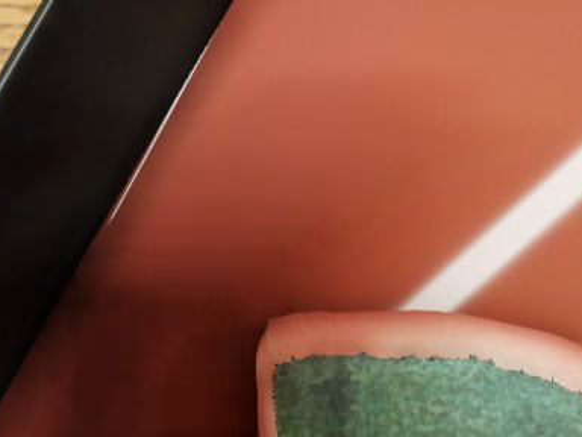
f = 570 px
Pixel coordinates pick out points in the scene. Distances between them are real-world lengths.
Checking: how far is the spot at (520, 31) from the spot at (259, 240)? -> roughly 2.4 inches
Judging from the image, how far is the spot at (93, 311) from the spot at (397, 158)? -> roughly 2.5 inches
Less than 7 inches from the camera: is that where the spot at (117, 242) is? -> yes
